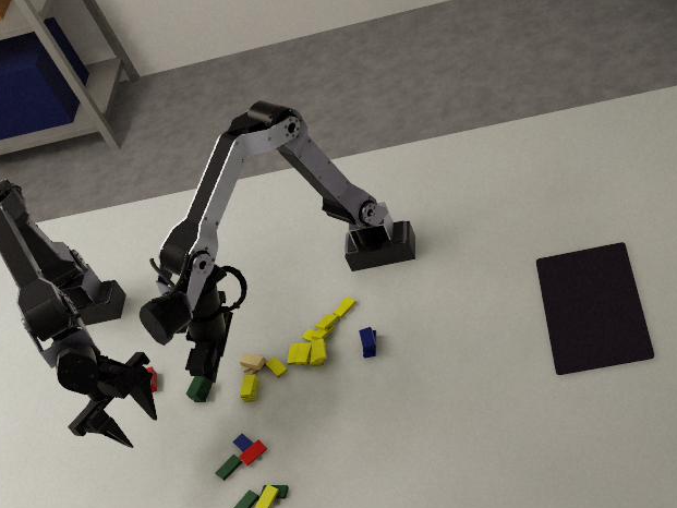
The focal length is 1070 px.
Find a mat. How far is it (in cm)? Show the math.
Pixel: (589, 328)
Edge pixels: (546, 317), (639, 300)
Size in pixels = √((639 - 546)² + (317 - 300)²) = 95 px
Actual size ≈ 15.6 cm
Distance from the camera = focal length × actual size / size in pixels = 1070 × 15.6 / 95 = 175.7 cm
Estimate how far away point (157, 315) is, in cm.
155.6
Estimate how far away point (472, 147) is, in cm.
211.3
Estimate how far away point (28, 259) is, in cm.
159.7
